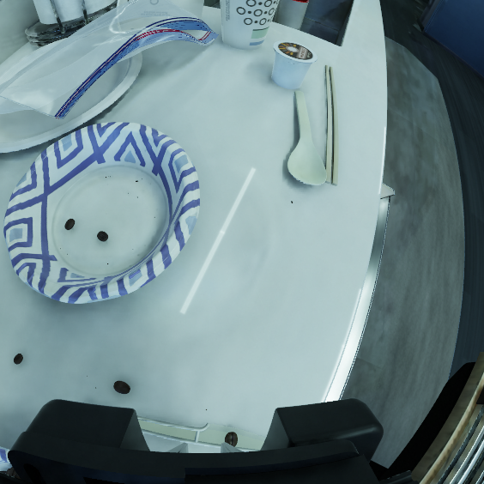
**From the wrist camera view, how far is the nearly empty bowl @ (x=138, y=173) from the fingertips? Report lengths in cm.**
21.1 centimeters.

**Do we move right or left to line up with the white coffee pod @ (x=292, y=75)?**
Right.

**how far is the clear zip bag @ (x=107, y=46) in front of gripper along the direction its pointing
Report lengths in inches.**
4.5 inches.

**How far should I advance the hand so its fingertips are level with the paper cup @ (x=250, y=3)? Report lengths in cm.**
17.6 centimeters.

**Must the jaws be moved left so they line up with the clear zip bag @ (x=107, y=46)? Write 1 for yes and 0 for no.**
1

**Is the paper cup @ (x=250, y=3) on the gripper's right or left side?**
Right.

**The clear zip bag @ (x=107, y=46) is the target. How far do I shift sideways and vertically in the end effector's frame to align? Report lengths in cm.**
Left 8.3 centimeters / up 27.4 centimeters.

